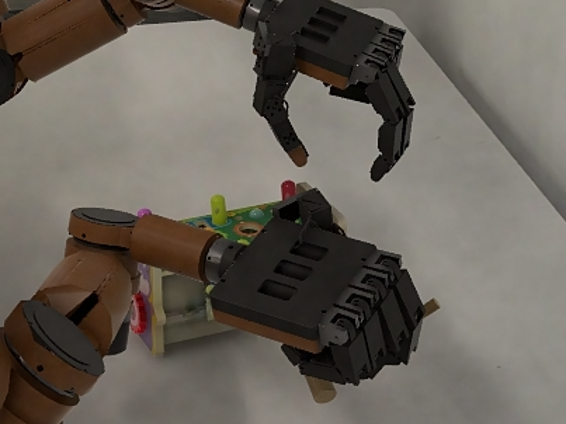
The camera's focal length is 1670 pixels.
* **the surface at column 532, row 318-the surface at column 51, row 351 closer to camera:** the surface at column 51, row 351
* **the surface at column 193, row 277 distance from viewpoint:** 1.64 m
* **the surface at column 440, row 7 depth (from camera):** 2.88 m
